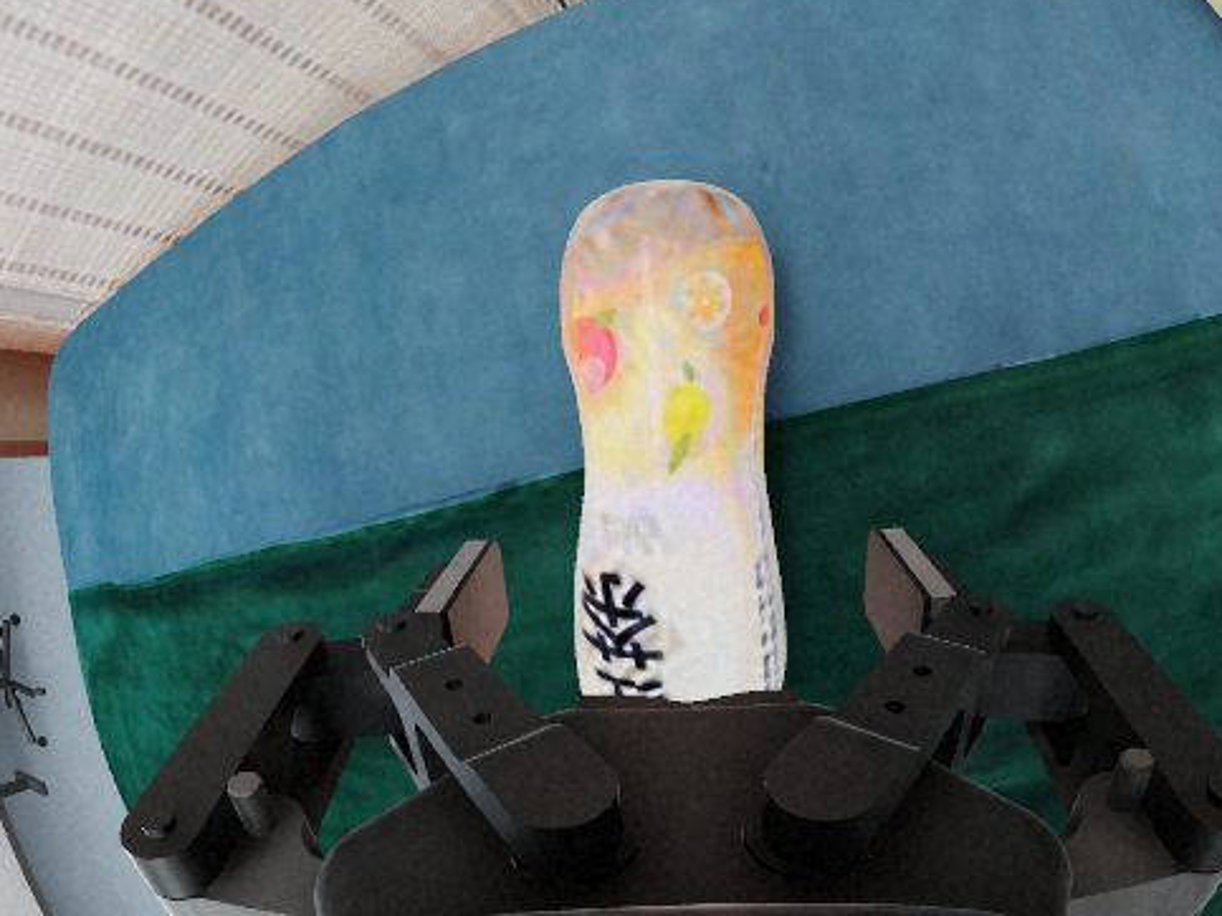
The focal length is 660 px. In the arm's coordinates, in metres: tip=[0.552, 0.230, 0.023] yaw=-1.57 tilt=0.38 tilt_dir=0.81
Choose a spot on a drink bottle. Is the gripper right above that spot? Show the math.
Drink bottle: pixel (676, 507)
Going straight down, the gripper lands at: (701, 554)
Error right in the picture ≈ -0.006 m
Error up in the picture ≈ 0.013 m
Picture right, in the arm's axes = (cos(yaw), sin(yaw)) = (cos(-1.57), sin(-1.57)) = (0.001, -1.000)
Picture up, in the arm's axes = (-sin(yaw), cos(yaw)) = (1.000, 0.001)
Move = error right × picture right + error up × picture up = -0.006 × (0.001, -1.000) + 0.013 × (1.000, 0.001) = (0.013, 0.006) m
Target = tip + move = (0.552, 0.230) + (0.013, 0.006) = (0.565, 0.236) m
Distance to move = √(0.013² + 0.006²) = 0.014 m
Lined up (within 0.02 m)? 0.014 < 0.02, so yes
